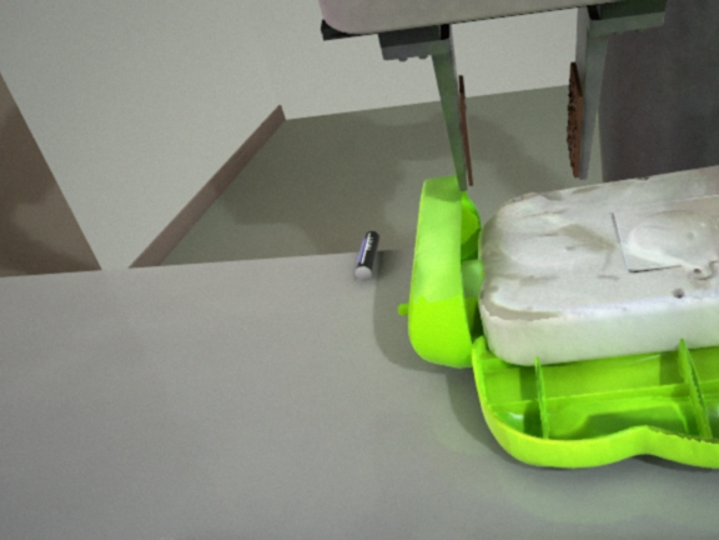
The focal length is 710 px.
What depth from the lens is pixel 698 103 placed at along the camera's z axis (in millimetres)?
504

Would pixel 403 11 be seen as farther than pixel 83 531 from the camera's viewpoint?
No

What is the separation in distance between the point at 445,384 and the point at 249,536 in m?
0.111

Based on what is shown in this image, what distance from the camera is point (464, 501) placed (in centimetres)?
27.6

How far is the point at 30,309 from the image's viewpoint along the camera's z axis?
50.7 cm

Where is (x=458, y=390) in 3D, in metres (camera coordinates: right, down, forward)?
(0.046, 0.056, 0.330)

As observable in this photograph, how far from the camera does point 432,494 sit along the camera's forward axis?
0.929ft

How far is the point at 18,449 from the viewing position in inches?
14.80

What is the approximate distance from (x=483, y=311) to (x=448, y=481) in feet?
0.237

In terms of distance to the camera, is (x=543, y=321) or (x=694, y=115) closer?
(x=543, y=321)

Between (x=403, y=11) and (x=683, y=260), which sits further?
(x=683, y=260)

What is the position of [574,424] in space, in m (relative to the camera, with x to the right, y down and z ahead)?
(0.088, 0.063, 0.287)

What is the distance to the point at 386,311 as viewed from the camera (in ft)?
1.305

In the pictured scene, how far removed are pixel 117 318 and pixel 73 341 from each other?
0.030 metres

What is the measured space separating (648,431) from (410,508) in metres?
0.096

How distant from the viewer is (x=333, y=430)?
1.077ft

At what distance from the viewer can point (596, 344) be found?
29.2cm
